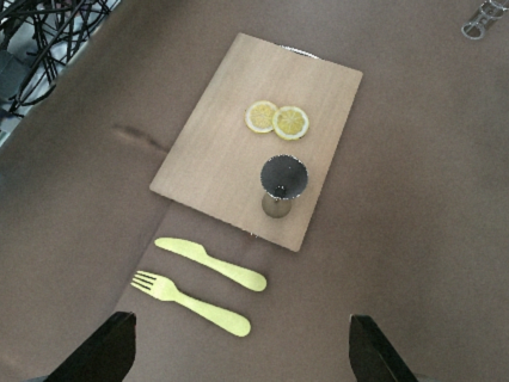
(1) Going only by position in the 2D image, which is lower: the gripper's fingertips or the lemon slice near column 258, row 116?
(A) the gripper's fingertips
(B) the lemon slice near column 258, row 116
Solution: A
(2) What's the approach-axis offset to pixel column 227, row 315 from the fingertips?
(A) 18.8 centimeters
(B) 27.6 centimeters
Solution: A
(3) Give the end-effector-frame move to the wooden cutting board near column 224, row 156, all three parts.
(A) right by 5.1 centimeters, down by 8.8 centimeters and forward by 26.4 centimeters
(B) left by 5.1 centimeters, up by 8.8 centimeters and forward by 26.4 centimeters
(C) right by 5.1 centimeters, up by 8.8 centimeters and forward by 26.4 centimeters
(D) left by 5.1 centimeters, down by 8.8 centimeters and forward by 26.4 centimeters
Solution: B
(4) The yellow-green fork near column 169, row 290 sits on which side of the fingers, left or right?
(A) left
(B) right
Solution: A
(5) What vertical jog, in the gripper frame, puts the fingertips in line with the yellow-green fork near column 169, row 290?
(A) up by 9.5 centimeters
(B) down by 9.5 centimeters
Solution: B
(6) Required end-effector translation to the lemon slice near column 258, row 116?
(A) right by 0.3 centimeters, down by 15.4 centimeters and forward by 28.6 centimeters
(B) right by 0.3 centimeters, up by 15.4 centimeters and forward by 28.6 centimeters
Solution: B
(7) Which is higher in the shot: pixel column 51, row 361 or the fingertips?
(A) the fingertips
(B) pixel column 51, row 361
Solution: A
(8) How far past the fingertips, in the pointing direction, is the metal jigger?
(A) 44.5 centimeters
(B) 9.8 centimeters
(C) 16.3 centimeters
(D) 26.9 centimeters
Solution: C
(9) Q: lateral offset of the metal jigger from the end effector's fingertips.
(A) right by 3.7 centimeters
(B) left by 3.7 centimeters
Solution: A
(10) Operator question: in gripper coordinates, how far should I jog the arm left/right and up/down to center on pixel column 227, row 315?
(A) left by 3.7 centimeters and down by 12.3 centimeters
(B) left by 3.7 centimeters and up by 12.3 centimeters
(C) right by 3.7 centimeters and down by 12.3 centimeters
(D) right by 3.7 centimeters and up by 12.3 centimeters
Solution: A
